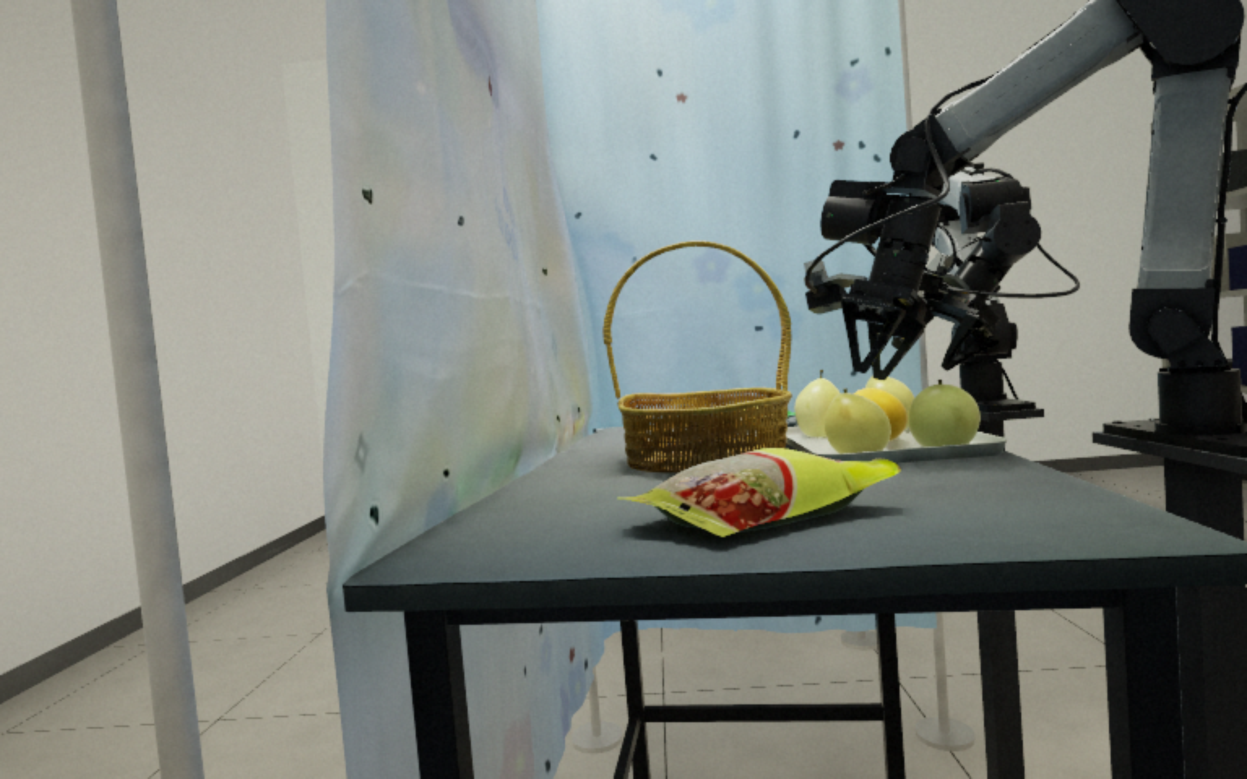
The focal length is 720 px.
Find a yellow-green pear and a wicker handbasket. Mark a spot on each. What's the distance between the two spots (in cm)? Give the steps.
Yellow-green pear: at (861, 434), depth ~ 82.2 cm
Wicker handbasket: at (721, 434), depth ~ 83.9 cm
Offset across the image ~ 15.7 cm
Depth offset = 83.9 - 82.2 = 1.7 cm
Distance = sqrt(offset across the image**2 + depth offset**2) = sqrt(15.7**2 + 1.7**2) = 15.8 cm
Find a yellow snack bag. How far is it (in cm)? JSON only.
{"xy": [780, 489], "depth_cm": 56.6}
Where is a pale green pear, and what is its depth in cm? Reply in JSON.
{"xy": [929, 413], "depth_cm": 82.5}
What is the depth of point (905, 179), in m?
0.801
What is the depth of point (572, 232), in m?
1.530
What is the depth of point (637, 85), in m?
1.516
